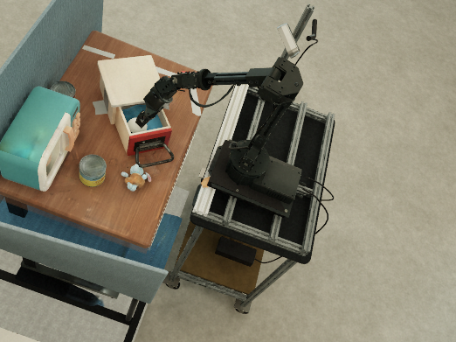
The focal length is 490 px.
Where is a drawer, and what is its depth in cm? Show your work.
Location: (153, 136)
Opposite edges: (121, 139), (171, 128)
Size in pixels = √((171 − 121)² + (139 − 128)²) = 51 px
Actual size ≈ 13.6 cm
Depth = focal length × actual size / size in pixels = 490 × 13.6 / 51 = 130.7 cm
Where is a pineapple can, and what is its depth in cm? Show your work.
Location: (96, 176)
Opposite edges: (92, 154), (92, 187)
Size in pixels = 187 − 154 = 33 px
Actual size ≈ 8.0 cm
Depth = focal length × actual size / size in pixels = 490 × 8.0 / 33 = 118.8 cm
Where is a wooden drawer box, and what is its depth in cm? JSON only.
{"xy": [127, 87], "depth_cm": 126.4}
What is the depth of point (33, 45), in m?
1.083
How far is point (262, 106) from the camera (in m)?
1.471
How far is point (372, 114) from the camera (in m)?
2.509
